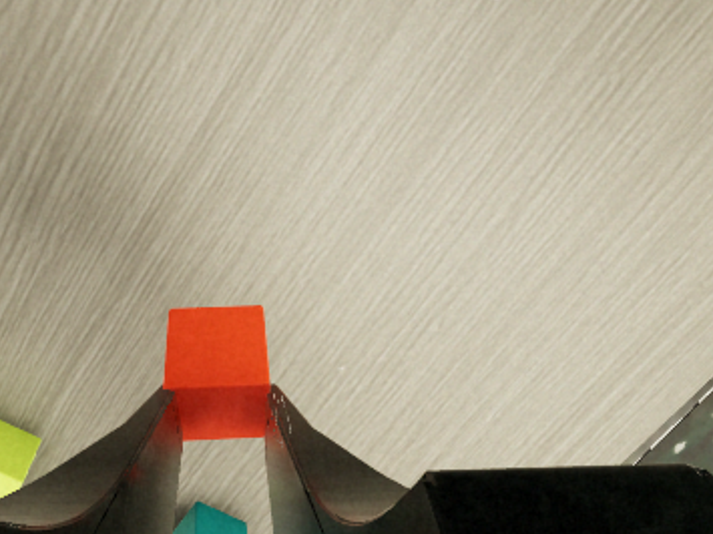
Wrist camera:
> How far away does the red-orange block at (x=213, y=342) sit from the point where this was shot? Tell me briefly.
Its depth is about 135 millimetres.
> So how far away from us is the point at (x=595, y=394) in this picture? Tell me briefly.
That's 262 millimetres.
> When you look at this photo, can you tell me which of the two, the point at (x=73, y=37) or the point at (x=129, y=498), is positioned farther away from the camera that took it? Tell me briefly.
The point at (x=73, y=37) is more distant.
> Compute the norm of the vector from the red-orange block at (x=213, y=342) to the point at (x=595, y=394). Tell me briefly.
approx 189 millimetres
